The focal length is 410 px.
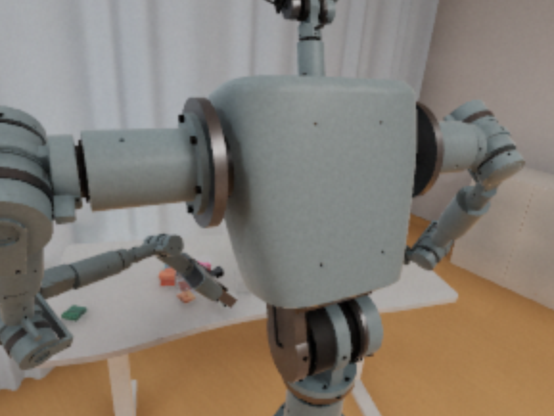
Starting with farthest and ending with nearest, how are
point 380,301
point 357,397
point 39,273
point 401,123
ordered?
point 357,397
point 380,301
point 39,273
point 401,123

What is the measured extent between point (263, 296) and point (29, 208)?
0.947ft

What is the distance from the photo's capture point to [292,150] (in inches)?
19.21

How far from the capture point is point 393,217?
56.8cm

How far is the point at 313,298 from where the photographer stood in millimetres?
527

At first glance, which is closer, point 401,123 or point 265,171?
point 265,171

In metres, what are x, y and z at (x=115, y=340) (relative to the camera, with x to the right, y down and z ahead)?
(-0.429, 0.354, 1.120)

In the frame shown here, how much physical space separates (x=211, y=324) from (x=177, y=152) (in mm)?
832

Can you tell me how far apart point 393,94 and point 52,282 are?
2.253 ft

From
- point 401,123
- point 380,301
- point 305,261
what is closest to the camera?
point 305,261

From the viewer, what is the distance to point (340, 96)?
506mm

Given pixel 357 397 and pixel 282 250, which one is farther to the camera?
pixel 357 397

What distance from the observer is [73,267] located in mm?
826

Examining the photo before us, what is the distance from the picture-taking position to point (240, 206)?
518mm

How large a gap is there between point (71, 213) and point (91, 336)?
0.831 m

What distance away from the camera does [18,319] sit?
67.7cm

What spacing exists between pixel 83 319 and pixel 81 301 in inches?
3.37

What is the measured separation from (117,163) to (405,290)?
1190 millimetres

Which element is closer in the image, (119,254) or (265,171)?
(265,171)

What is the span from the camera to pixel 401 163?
56.4 centimetres

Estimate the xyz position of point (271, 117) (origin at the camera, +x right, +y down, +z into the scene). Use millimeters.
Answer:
(-6, -105, 477)

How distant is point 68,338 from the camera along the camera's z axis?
0.722m

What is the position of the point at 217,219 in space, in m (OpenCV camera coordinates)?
(-0.072, 0.014, 0.500)
